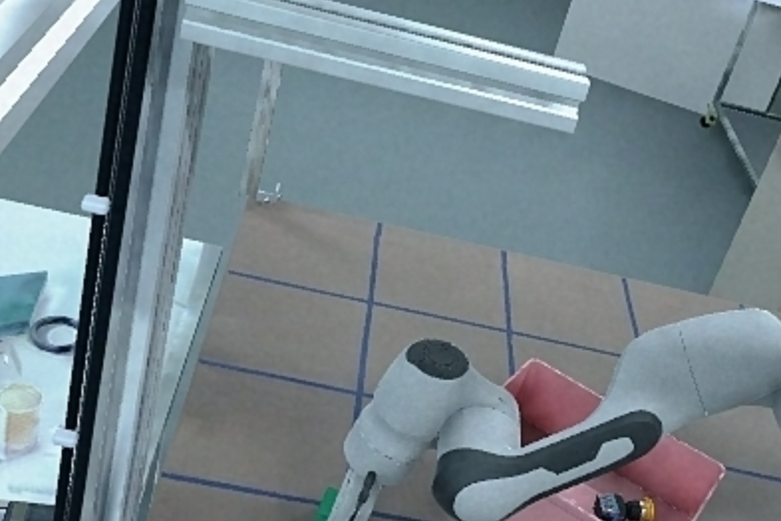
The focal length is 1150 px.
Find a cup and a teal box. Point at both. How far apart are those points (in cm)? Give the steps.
Cup: pixel (22, 424), depth: about 150.2 cm
Teal box: pixel (16, 293), depth: about 177.3 cm
Gap across the image: about 19.2 cm
Depth gap = 177.3 - 150.2 = 27.1 cm
Straight-line distance = sqrt(gap across the image^2 + depth gap^2) = sqrt(19.2^2 + 27.1^2) = 33.2 cm
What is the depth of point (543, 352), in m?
1.913
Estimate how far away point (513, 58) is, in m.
0.623
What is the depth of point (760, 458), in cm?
182.5
